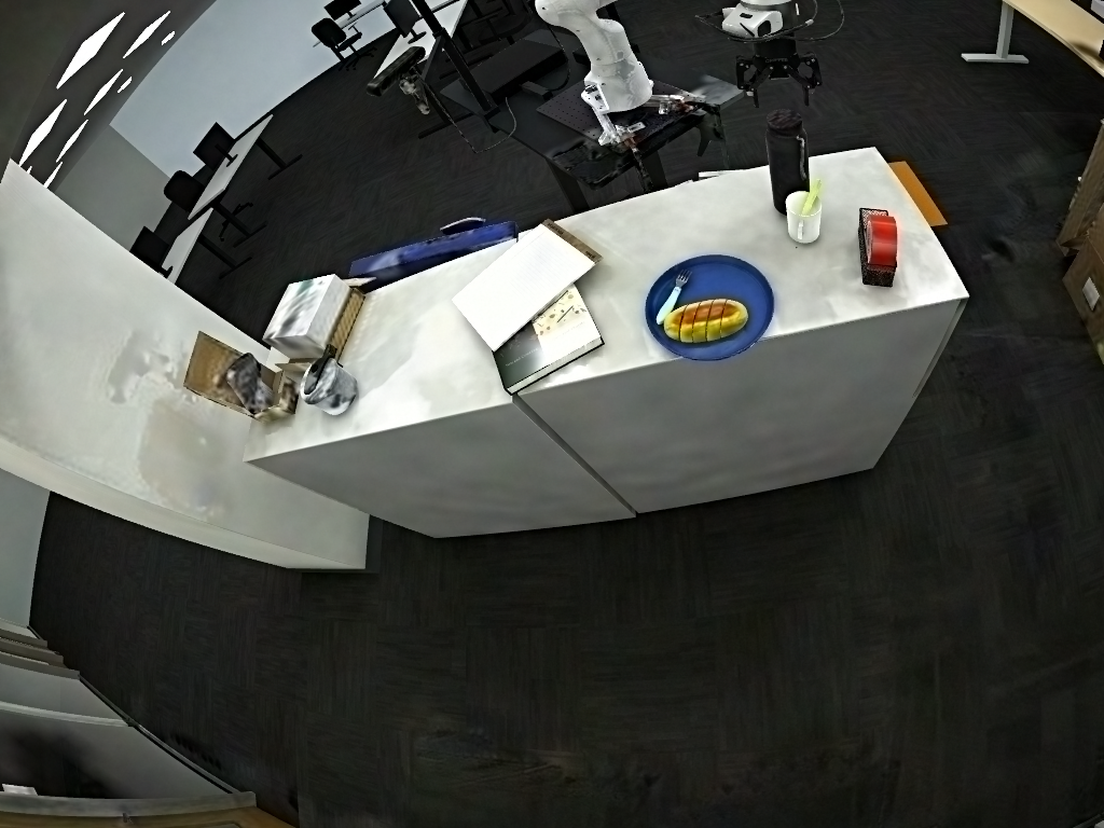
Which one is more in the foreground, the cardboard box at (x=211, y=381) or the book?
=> The book
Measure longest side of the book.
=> 213 millimetres
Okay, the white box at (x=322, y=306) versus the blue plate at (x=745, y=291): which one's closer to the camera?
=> The blue plate
